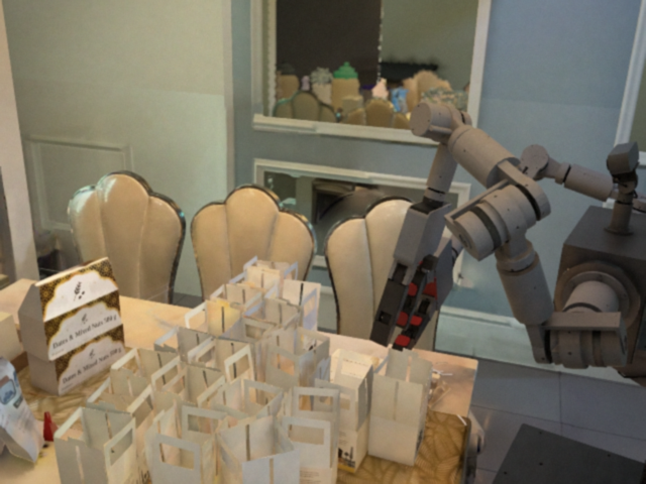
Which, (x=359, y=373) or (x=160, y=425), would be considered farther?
(x=359, y=373)

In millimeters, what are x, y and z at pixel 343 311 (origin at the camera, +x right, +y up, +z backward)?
(70, -234, -2295)

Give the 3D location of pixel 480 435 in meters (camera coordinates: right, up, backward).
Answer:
(0.461, -0.565, -1.985)

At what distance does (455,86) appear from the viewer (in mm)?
2875

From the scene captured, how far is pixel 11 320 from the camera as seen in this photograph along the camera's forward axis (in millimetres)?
1713

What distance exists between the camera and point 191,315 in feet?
5.328

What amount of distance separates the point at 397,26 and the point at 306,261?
119.8 centimetres

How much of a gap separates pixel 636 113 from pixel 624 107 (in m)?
0.059

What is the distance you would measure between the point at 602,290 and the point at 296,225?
1.104 m

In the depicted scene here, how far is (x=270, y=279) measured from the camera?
73.06 inches

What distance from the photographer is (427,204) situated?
4.454ft

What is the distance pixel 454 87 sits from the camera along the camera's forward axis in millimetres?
2877

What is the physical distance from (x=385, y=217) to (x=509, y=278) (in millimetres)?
1064

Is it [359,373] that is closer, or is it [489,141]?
[489,141]

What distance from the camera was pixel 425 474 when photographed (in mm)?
1421

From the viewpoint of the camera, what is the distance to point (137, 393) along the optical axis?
1374mm

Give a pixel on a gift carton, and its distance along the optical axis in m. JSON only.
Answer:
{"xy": [58, 311], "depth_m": 1.586}

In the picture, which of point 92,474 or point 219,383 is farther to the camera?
point 219,383
